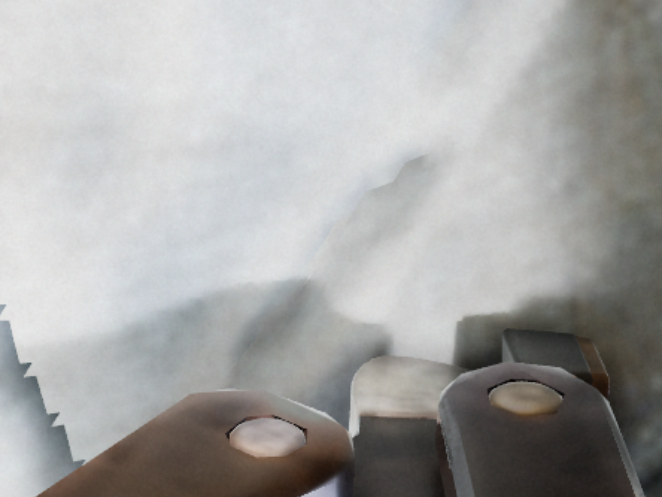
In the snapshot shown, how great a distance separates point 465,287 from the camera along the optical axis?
0.141m

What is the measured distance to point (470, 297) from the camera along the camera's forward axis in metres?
0.141

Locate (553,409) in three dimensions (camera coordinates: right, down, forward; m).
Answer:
(0.015, 0.011, 0.123)

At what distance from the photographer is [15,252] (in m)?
0.140

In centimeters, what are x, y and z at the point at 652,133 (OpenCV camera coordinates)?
(2.4, -0.9, 13.4)

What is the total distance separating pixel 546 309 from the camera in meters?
0.140

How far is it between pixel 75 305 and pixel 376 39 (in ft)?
0.107

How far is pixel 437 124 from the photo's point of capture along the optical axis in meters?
0.146

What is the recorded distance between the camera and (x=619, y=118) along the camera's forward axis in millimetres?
135

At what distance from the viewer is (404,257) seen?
0.141 m

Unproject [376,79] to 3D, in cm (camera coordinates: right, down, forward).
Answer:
(0.4, -1.4, 14.6)

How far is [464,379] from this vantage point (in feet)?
0.414

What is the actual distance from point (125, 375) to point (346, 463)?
35 mm

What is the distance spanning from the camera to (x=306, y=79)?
0.474 ft
